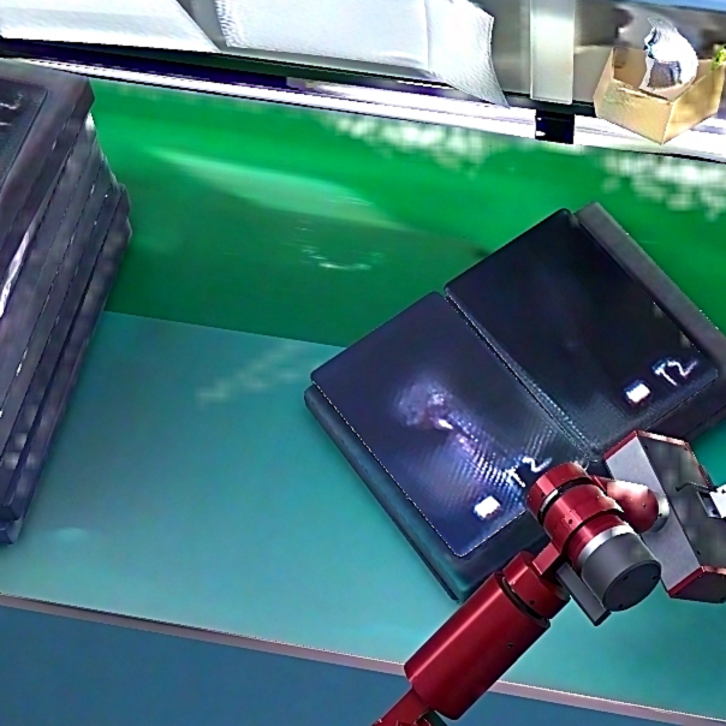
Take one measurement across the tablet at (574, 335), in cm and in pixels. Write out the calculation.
Physical size ≈ 16.5 cm
Edge pixels: (521, 382), (636, 283)
Size in pixels = sqrt((636 - 521)^2 + (382 - 283)^2) = 152 px
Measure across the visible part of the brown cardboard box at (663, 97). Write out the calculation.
Physical size ≈ 13.3 cm
Edge pixels: (595, 90), (718, 104)
Size in pixels = sqrt((718 - 595)^2 + (104 - 90)^2) = 124 px
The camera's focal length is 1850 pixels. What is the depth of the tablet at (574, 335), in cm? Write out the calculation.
Distance from the camera = focal length * physical size / size in pixels = 1850 * 16.5 / 152 = 200.8 cm
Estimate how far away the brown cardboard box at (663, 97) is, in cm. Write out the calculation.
Distance from the camera = focal length * physical size / size in pixels = 1850 * 13.3 / 124 = 198.4 cm
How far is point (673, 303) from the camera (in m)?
1.928
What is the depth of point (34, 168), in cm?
173.4
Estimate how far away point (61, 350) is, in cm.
189.5
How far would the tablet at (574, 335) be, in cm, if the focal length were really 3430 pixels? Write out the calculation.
Distance from the camera = focal length * physical size / size in pixels = 3430 * 16.5 / 152 = 372.3 cm
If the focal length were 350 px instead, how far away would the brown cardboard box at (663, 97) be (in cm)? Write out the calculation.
Distance from the camera = focal length * physical size / size in pixels = 350 * 13.3 / 124 = 37.5 cm
